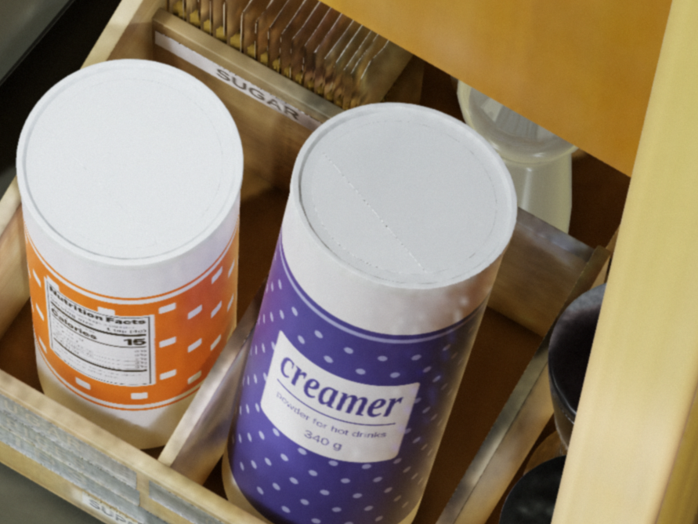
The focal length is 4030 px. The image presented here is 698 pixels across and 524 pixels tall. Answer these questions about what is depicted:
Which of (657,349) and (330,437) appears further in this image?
(330,437)

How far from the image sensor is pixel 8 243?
1.48 metres

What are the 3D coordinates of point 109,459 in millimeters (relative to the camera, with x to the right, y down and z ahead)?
(-86, 71, 1447)

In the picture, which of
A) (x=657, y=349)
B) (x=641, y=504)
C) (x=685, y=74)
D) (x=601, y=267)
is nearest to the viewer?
(x=685, y=74)

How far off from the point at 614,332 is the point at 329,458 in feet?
2.50

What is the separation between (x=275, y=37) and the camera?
4.829 feet

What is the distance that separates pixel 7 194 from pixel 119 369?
77 mm

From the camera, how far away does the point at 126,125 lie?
1380 mm

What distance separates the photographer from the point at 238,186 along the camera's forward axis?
1371mm

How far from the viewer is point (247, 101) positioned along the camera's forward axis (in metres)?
1.51

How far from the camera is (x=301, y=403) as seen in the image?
1.41 m

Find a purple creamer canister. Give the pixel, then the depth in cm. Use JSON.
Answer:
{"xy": [341, 274], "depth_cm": 134.7}

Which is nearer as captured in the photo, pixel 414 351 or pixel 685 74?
pixel 685 74

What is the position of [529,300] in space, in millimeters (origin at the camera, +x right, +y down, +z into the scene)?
(68, 15, 1525)

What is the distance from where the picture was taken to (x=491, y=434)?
4.713 feet

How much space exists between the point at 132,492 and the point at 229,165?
0.15m

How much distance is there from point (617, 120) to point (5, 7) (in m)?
0.50

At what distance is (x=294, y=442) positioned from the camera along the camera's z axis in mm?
1434
